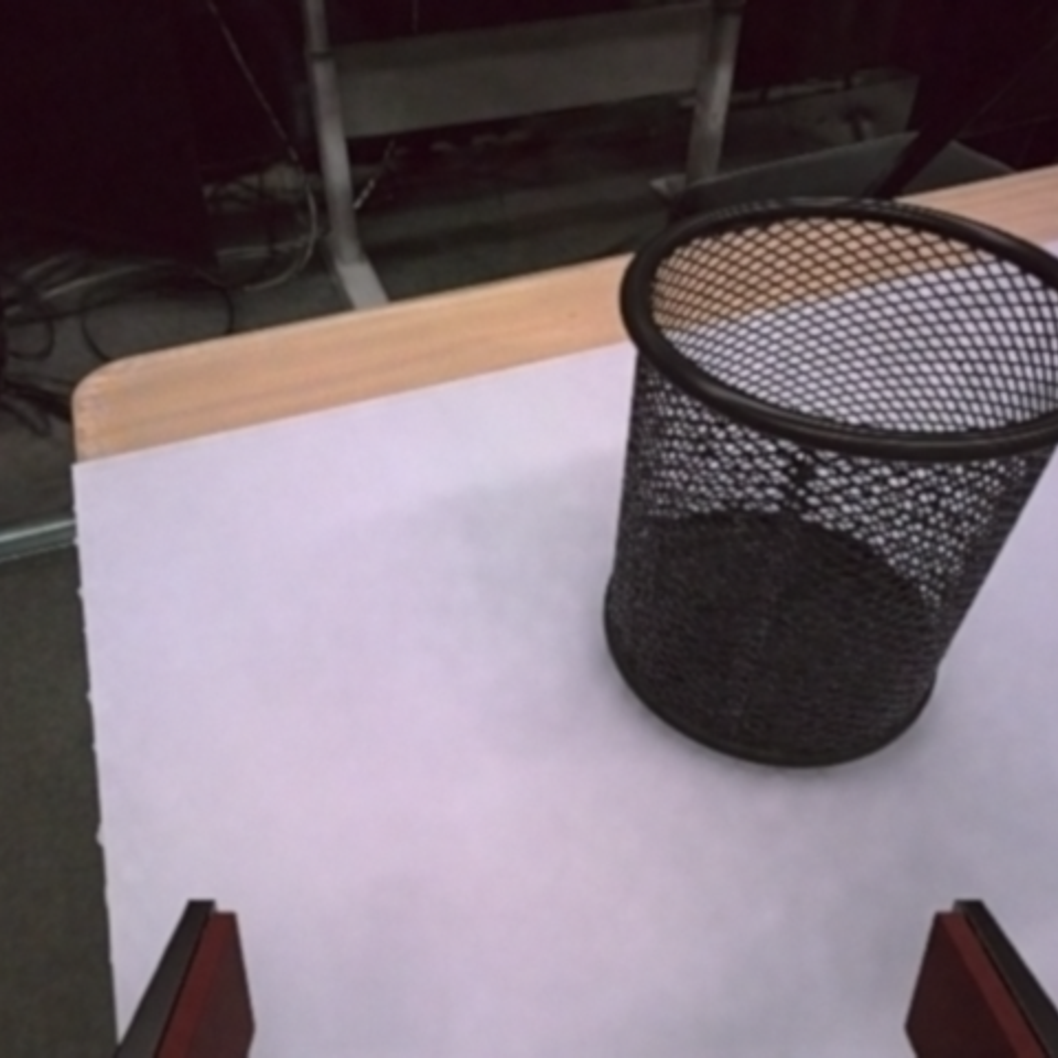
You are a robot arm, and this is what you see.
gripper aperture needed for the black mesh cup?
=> Approximately 81 mm.
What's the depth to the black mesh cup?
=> Depth: 178 mm.
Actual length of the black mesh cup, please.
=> I'd guess 129 mm.
